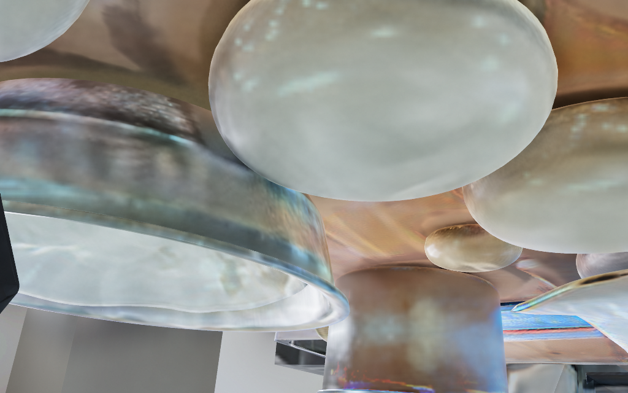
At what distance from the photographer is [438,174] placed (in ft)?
0.597

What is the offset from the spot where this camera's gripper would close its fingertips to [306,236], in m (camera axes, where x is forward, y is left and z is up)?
(0.134, 0.004, -0.013)

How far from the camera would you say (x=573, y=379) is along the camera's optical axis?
2.555ft

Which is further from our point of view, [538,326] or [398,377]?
[538,326]

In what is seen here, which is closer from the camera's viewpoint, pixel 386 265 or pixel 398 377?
pixel 398 377

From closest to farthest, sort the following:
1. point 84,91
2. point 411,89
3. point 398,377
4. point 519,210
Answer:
point 411,89
point 84,91
point 519,210
point 398,377

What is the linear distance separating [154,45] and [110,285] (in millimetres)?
173

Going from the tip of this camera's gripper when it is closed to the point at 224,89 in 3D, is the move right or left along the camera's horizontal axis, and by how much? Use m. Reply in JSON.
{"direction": "left", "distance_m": 0.026}

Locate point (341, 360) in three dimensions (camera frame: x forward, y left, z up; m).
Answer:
(0.395, -0.018, -0.109)

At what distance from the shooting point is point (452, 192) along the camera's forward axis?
0.277 metres

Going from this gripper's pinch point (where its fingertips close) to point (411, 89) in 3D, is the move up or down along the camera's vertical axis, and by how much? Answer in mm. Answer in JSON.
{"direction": "up", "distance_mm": 28}

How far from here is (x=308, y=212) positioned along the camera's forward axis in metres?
0.225

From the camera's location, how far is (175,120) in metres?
0.195

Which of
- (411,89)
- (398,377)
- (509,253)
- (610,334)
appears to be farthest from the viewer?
(610,334)

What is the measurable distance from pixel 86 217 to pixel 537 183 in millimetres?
144

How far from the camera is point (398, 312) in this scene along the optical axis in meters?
0.384

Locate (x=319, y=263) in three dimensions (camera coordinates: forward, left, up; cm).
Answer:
(21.9, -0.2, -2.5)

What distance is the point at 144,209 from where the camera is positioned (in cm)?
17.0

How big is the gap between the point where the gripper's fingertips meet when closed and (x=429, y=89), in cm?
7.6

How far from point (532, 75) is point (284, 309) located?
0.191 m

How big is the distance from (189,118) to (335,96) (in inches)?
2.68

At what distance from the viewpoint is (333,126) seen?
0.527 feet

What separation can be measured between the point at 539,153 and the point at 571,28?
0.046m

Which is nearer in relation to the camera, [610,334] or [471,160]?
[471,160]

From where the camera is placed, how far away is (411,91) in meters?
0.148

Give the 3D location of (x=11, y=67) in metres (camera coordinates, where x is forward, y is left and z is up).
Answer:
(0.207, 0.105, 0.045)

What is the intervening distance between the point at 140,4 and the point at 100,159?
0.150 feet
